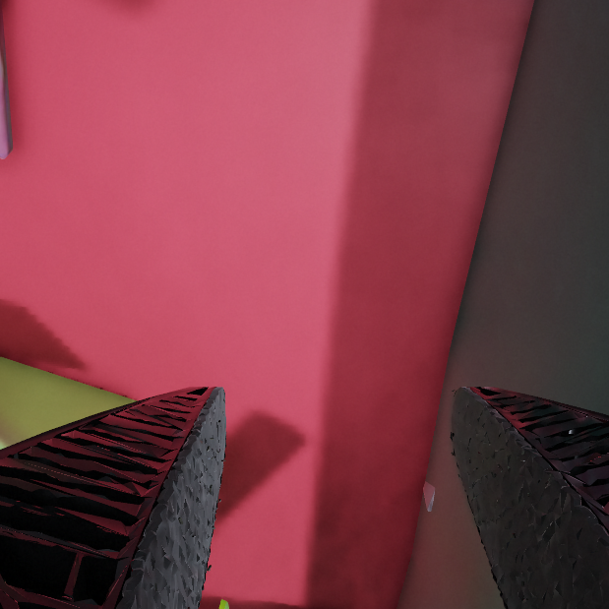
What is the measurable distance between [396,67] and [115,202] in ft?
0.384

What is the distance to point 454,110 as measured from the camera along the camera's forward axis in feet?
0.900

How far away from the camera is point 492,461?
0.335 feet

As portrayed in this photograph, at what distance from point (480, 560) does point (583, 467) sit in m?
0.218

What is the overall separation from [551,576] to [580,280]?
0.144 meters

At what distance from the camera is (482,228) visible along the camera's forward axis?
29.3cm

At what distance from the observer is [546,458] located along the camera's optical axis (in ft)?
0.284

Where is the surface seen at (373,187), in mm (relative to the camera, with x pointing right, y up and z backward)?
(26, 45, -289)

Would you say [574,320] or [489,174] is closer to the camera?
[574,320]

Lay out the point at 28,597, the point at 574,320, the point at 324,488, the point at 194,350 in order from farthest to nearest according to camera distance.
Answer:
the point at 324,488
the point at 194,350
the point at 574,320
the point at 28,597

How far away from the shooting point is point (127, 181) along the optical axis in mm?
288

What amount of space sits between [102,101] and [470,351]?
0.169m

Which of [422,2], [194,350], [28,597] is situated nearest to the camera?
[28,597]

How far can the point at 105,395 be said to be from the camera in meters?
0.335

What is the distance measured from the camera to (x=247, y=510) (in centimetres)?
37.9

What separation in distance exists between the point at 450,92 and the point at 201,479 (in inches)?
8.30

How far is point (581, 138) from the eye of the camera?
0.216m

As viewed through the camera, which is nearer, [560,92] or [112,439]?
[112,439]

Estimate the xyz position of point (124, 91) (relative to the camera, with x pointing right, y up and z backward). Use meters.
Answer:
(-0.064, 0.076, -0.270)

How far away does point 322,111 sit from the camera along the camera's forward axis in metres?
0.274

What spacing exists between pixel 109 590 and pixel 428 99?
0.239 metres

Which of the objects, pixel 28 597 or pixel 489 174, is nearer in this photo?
pixel 28 597

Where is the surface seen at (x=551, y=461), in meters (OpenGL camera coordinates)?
(0.028, -0.018, -0.086)
